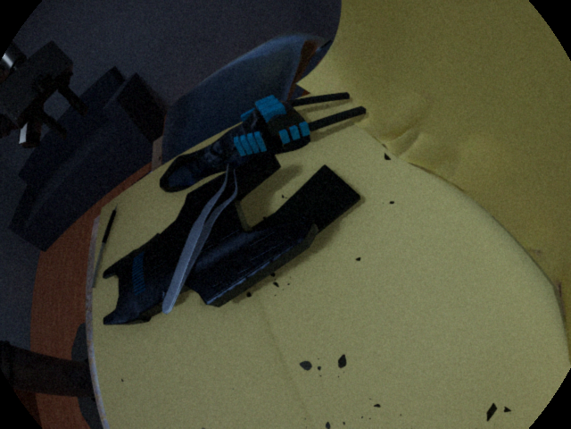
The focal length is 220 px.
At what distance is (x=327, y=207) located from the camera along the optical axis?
16.3 cm

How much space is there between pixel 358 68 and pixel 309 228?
0.758 ft

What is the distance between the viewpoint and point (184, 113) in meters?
0.466

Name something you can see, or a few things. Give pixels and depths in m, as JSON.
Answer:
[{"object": "curved silver tweezers", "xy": [192, 241], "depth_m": 0.144}]

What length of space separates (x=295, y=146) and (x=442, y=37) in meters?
0.185

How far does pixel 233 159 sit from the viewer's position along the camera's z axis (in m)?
0.214

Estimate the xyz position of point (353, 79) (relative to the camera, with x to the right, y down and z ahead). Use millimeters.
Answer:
(86, -170, 238)

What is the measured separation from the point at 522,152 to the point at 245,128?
0.256 m

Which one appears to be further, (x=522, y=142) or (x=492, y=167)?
(x=492, y=167)

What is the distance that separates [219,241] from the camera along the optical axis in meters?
0.144

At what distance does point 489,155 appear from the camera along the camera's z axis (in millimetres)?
125

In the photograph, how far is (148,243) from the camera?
178 millimetres

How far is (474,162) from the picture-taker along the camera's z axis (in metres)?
0.139

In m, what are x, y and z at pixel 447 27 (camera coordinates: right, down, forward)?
(0.140, -0.161, 0.106)

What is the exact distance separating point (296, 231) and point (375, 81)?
20.9 cm

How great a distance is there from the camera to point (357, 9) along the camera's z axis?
0.186 m

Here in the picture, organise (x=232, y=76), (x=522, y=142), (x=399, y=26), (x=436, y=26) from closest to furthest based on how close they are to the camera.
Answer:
(x=522, y=142), (x=436, y=26), (x=399, y=26), (x=232, y=76)

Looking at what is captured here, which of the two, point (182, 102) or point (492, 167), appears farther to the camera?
point (182, 102)
